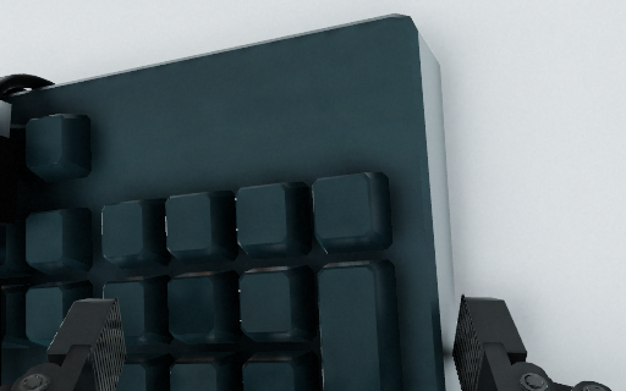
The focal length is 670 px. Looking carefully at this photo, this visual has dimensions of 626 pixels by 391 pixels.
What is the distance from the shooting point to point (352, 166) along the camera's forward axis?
0.496ft

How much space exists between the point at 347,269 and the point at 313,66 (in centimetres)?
4.9

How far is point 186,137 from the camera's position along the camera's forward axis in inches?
6.66

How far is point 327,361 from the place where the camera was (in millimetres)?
140

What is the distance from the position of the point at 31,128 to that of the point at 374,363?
0.362 feet

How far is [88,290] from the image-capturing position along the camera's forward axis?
17.5 centimetres

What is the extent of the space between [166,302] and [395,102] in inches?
2.88

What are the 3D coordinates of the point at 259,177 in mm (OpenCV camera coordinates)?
(-13, -4, 160)

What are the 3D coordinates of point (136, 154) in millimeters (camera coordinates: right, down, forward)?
(-46, -11, 175)

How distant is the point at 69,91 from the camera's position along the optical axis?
0.186 meters

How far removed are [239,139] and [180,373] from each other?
0.185ft

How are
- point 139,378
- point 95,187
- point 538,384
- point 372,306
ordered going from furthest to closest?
1. point 95,187
2. point 139,378
3. point 372,306
4. point 538,384

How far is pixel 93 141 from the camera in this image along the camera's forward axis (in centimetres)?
18.1

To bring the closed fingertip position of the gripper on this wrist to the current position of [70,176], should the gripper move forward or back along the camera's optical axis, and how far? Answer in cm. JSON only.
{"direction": "forward", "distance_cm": 3.4}

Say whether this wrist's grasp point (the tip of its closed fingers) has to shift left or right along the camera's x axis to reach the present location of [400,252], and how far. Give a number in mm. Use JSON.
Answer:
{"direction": "right", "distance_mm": 24}

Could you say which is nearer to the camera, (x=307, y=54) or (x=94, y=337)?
(x=94, y=337)

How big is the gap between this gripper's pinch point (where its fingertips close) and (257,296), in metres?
0.009

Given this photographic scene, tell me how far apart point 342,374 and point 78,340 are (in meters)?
0.053

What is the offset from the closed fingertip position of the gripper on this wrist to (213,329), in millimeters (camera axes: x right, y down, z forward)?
(-17, 3, 5)

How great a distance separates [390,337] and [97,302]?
6.1 cm

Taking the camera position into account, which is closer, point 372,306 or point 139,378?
point 372,306

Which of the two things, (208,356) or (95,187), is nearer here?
(208,356)

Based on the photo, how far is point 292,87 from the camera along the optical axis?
6.25 inches

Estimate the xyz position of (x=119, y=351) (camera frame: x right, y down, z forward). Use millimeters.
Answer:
(-41, 33, 144)

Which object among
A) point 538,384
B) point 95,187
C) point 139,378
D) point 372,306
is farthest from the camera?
point 95,187

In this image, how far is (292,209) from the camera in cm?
14.9

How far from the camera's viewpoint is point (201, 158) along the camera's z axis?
167 millimetres
